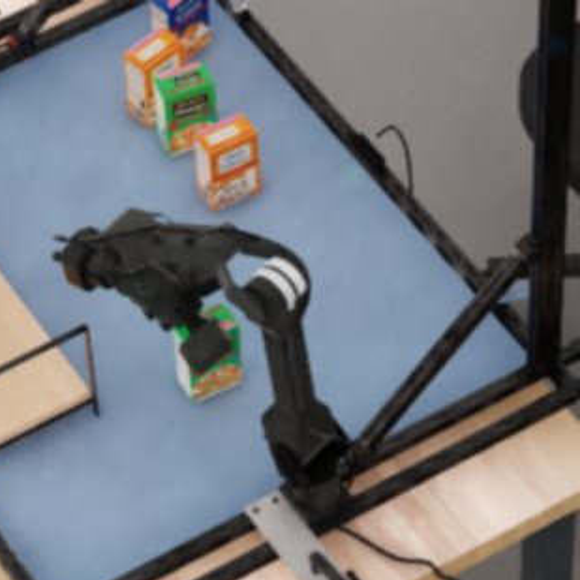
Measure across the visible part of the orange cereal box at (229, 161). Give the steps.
Physical span: about 8.4 cm
Edges: (197, 165), (258, 159)
Apparent span = sqrt((258 - 197)^2 + (165 - 159)^2) = 61 px
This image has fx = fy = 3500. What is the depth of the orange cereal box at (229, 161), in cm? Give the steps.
Distance = focal length * physical span / apparent span = 3500 * 8.4 / 61 = 482.0 cm
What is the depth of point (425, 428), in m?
4.476
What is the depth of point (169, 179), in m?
4.796
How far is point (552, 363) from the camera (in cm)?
453.4
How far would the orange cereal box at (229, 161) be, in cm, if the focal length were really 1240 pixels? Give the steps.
Distance = focal length * physical span / apparent span = 1240 * 8.4 / 61 = 170.8 cm
